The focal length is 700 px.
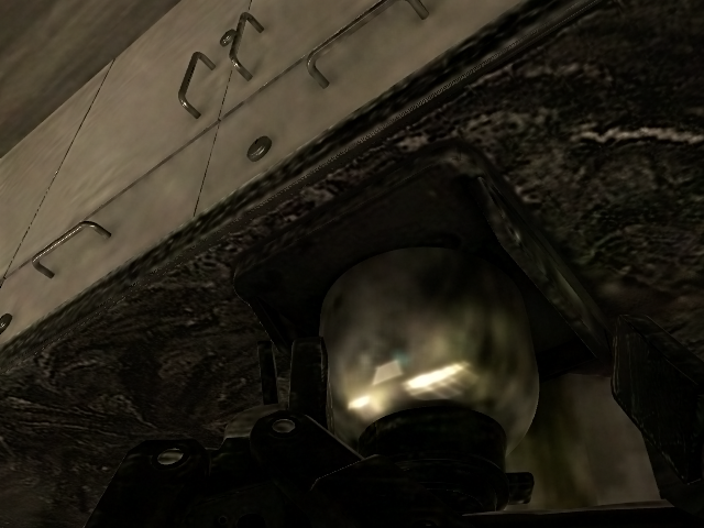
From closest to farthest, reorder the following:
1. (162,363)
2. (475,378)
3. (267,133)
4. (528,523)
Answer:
(528,523) < (475,378) < (267,133) < (162,363)

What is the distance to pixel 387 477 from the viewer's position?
96 millimetres

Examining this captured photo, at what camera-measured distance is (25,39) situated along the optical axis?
138.2 cm

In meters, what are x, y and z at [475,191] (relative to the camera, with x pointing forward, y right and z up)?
(0.473, 0.084, 0.049)

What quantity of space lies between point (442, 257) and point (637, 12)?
7.95 inches

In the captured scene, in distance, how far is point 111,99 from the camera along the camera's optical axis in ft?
3.611

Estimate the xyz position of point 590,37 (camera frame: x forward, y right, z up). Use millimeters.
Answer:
(415, 142, 135)

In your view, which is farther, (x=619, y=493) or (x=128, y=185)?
(x=128, y=185)

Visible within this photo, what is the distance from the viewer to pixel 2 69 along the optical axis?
1434 mm

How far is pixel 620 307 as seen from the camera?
0.589 meters

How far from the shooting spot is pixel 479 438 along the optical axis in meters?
0.453

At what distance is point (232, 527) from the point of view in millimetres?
114

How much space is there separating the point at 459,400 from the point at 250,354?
25.5cm

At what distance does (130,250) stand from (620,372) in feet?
1.893

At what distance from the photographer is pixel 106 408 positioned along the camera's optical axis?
0.726 m

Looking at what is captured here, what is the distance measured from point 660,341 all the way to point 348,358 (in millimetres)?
346

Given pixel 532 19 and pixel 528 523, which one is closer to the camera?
pixel 528 523
